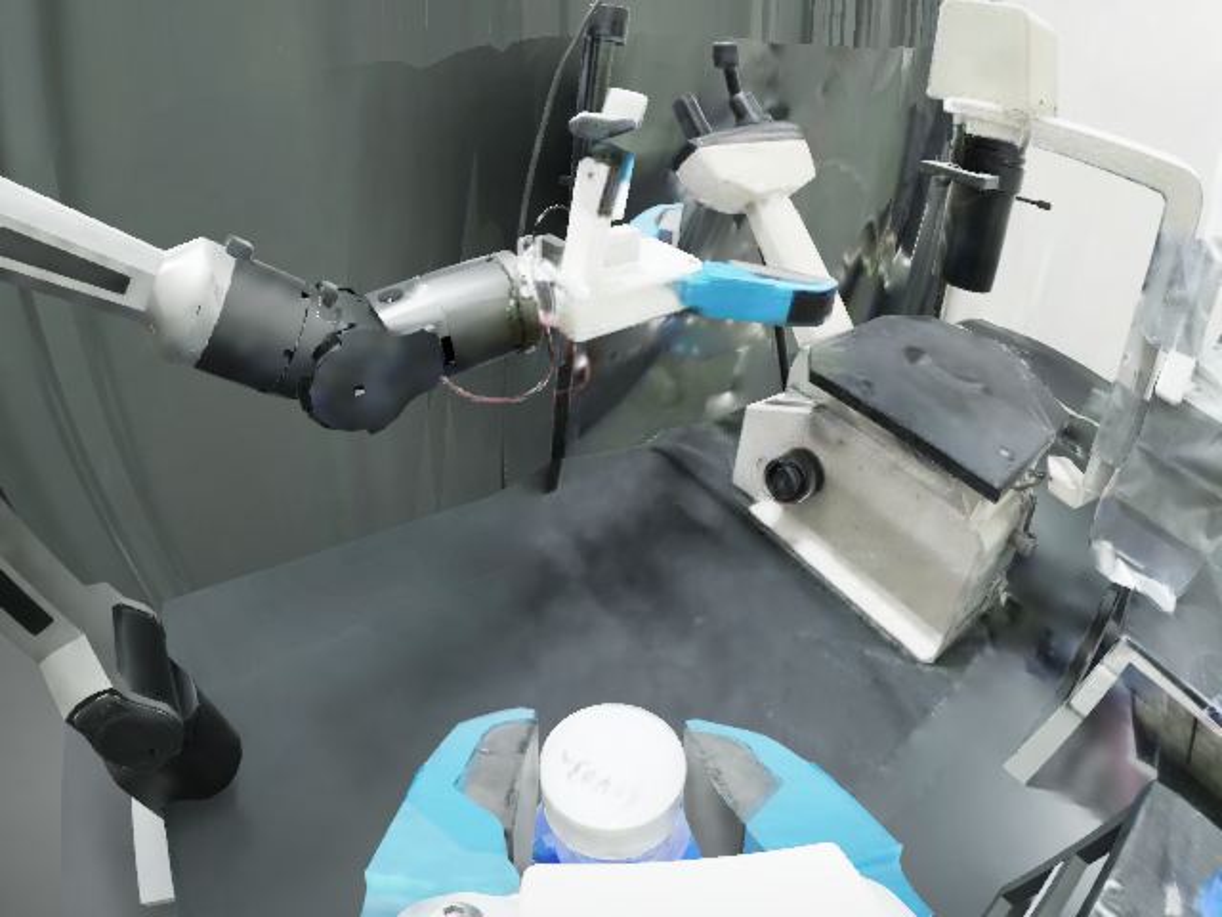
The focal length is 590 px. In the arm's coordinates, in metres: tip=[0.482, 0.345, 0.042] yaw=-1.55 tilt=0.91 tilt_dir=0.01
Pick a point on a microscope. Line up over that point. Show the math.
Microscope: at (879, 405)
Where the gripper would land: (611, 823)
Offset right in the picture ≈ 0.176 m
Offset up in the picture ≈ 0.231 m
Picture right, in the arm's axes = (cos(yaw), sin(yaw)) = (cos(-1.55), sin(-1.55)) = (0.021, -1.000)
Picture up, in the arm's axes = (-sin(yaw), cos(yaw)) = (1.000, 0.021)
Move = offset right * picture right + offset up * picture up = 0.176 * (0.021, -1.000) + 0.231 * (1.000, 0.021) = (0.235, -0.171) m
Target = tip + move = (0.482, 0.345) + (0.235, -0.171) = (0.717, 0.174) m
Length of the move = sqrt(0.235^2 + (-0.171)^2) = 0.291 m
Lined up to begin with (within 0.02 m)? 0.291 >= 0.02, so no
